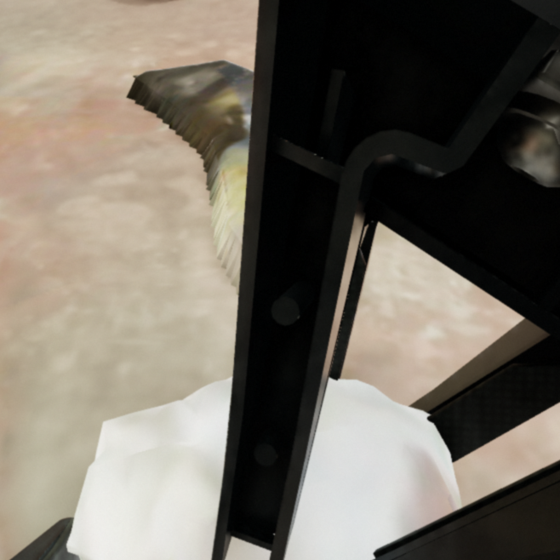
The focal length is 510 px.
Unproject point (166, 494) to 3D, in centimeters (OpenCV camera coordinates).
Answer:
(-1.5, 2.9, 6.9)

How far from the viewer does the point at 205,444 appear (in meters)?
0.077

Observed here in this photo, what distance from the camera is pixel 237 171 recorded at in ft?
0.897

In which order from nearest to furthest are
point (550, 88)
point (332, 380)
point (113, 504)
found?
point (550, 88) < point (113, 504) < point (332, 380)

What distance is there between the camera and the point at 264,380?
2.36 inches

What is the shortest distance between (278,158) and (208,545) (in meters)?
0.049

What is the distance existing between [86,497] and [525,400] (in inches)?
2.73

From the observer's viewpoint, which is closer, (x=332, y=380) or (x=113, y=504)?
(x=113, y=504)

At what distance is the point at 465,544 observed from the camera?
55 mm

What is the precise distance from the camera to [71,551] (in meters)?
0.066

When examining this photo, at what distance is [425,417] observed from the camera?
0.089 m

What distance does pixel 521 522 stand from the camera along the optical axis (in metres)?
0.052

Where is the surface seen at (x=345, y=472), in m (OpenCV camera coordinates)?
(0.009, 0.027, 0.073)

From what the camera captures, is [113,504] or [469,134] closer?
[469,134]

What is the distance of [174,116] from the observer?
0.333 m

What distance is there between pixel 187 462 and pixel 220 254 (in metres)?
0.188

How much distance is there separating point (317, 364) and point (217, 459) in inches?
1.35

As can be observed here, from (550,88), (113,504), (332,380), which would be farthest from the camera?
(332,380)

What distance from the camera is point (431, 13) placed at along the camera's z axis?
3.9 cm

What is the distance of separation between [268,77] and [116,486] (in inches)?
2.30

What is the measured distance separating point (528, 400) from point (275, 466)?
0.156ft

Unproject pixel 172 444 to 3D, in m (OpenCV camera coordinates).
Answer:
(-0.016, 0.024, 0.075)

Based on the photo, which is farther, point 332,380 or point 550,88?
point 332,380
